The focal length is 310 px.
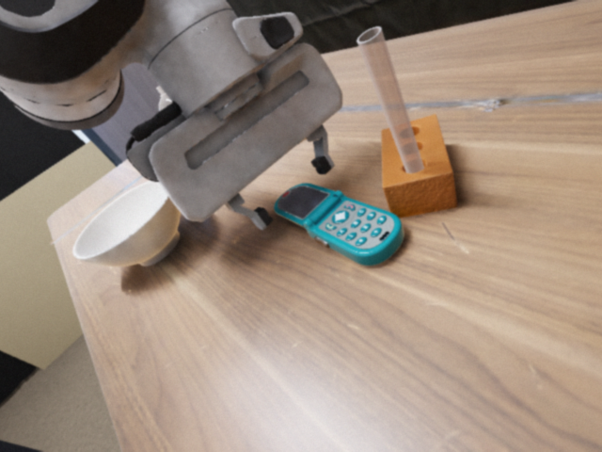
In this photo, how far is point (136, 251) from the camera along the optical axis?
35.2 cm

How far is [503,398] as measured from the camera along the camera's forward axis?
0.160m

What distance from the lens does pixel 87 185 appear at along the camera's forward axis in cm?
174.9

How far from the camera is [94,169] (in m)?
1.755

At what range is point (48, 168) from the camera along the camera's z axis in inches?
64.80

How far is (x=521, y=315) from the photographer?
0.183m

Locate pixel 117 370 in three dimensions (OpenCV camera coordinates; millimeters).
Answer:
(-173, 136, 294)

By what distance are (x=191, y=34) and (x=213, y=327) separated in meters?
0.238

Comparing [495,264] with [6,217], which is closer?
[495,264]

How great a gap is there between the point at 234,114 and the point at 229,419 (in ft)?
0.783

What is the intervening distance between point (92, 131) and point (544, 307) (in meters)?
2.138

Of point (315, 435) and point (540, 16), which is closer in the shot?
point (315, 435)

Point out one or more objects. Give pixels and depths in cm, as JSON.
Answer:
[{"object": "teal flip phone", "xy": [319, 216], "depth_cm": 29.6}, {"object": "white bowl", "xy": [144, 215], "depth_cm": 45.0}, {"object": "clear test tube", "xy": [377, 68], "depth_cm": 19.1}]

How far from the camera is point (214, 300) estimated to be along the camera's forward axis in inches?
12.01

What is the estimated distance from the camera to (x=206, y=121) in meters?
0.262

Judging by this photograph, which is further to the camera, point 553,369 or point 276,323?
point 276,323

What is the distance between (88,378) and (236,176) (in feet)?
6.185

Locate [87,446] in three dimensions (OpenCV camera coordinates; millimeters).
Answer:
(-900, 932, 1318)
